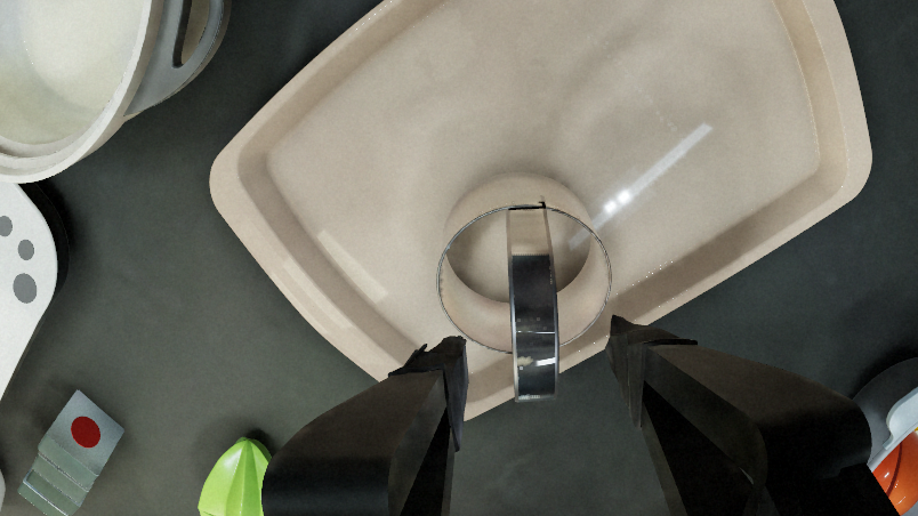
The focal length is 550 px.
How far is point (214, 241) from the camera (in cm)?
19.3
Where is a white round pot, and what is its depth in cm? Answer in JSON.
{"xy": [72, 40], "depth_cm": 13.7}
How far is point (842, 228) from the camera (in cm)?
20.2
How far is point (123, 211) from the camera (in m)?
0.182
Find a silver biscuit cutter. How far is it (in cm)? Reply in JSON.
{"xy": [532, 264], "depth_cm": 13.7}
